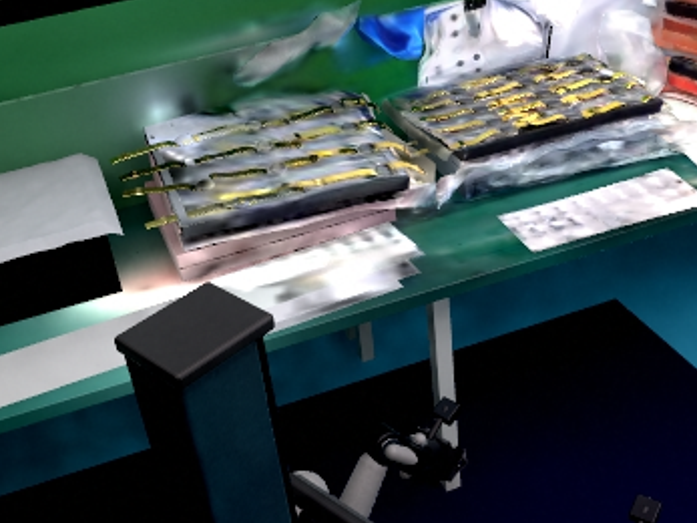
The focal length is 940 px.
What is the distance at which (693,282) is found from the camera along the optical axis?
2.999 metres

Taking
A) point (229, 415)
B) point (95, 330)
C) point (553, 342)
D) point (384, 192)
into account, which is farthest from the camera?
point (553, 342)

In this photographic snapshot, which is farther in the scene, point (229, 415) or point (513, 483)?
point (513, 483)

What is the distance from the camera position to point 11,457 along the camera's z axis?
103.87 inches

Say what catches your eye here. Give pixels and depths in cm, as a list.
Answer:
- clear plastic bag (643, 147): 214.4 cm

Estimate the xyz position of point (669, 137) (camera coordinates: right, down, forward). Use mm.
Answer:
(754, -290, 2226)

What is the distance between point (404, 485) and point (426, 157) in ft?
2.736

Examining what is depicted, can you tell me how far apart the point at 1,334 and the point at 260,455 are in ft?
3.333

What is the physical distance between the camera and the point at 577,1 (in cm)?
232.7

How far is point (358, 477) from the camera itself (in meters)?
1.674

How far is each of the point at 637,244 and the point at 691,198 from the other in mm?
1256

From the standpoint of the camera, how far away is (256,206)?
6.224 feet

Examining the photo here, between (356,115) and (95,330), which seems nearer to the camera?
(95,330)

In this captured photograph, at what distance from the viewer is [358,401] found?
2.679 meters

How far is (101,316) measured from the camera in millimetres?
1856

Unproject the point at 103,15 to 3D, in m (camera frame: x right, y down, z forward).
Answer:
(-0.544, -0.546, 2.064)

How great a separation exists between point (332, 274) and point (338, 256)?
0.221ft

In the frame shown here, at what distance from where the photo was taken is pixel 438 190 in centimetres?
204.9
